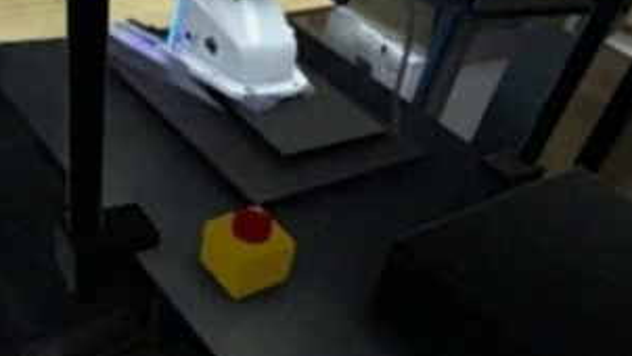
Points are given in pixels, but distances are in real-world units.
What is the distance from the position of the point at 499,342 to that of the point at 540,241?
0.546ft

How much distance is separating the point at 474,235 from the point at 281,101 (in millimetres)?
368

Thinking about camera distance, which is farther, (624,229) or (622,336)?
(624,229)

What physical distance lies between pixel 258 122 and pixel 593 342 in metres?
0.480

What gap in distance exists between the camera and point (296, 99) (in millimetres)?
911

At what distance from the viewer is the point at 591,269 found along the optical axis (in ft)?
2.104

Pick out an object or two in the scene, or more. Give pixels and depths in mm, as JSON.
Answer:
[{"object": "emergency stop box", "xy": [264, 246], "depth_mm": 609}]

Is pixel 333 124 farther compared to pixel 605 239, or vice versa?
pixel 333 124

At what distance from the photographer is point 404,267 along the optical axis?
601 mm

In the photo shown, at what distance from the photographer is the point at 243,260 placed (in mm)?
588

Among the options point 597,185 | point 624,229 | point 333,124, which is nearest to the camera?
point 624,229

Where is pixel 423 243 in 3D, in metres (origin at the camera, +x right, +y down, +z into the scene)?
(0.105, 0.065, 0.611)

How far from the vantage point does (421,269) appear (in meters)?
0.585

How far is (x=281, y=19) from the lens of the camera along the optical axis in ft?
2.944

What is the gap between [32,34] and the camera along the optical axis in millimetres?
1095

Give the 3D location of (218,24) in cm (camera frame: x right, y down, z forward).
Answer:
(-13.1, -20.3, 86.1)

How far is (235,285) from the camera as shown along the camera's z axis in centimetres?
60.4

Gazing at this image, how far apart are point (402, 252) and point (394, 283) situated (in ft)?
0.125
